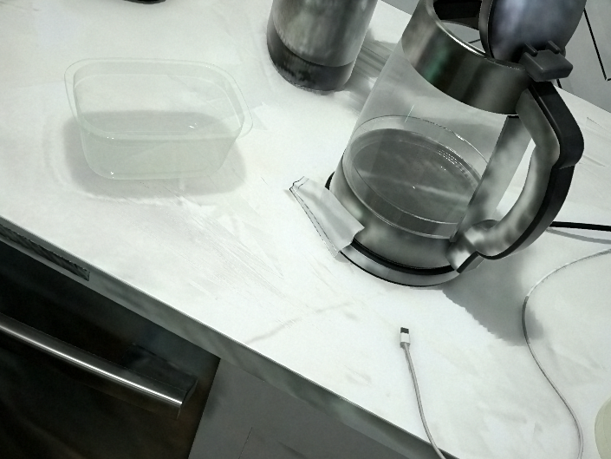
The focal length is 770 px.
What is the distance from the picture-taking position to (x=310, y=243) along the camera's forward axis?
0.71 metres

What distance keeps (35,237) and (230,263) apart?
0.16m

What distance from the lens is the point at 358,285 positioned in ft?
2.27

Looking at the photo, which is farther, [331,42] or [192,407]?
[331,42]

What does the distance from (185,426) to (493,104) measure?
17.02 inches

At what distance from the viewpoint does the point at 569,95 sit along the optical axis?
1.04 meters

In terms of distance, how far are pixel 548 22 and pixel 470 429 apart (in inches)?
12.70

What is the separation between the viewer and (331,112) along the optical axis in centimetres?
86.5

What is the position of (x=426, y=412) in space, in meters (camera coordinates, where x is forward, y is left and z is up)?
(0.614, -0.097, -0.147)

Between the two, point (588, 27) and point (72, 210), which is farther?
point (588, 27)

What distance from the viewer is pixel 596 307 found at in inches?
29.76

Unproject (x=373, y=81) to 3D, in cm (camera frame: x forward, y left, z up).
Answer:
(93.4, -8.3, 18.0)

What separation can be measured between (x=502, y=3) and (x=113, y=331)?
44.1 cm

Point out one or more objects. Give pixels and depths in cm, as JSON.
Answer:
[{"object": "clear container", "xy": [155, 122], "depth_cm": 76.7}, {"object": "white charging cable", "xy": [406, 339], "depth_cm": 65.2}, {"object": "metal utensil pot", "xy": [300, 41], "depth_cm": 84.3}, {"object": "glass kettle", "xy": [425, 112], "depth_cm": 60.0}]

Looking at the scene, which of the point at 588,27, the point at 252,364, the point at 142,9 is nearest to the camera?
the point at 252,364

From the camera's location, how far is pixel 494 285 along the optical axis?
0.74 meters

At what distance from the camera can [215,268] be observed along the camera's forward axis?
0.66m

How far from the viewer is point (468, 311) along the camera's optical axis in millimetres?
705
